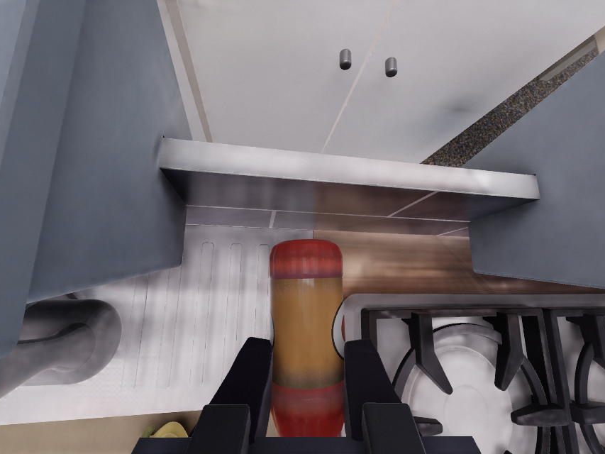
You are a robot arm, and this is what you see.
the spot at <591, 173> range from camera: 9.6 cm
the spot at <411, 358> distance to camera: 16.2 cm
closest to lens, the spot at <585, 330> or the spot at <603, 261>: the spot at <603, 261>
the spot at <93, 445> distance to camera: 23.1 cm
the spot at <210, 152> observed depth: 9.7 cm
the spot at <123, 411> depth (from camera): 15.8 cm
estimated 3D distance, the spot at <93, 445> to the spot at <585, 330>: 39.8 cm
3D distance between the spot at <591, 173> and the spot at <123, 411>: 25.2 cm
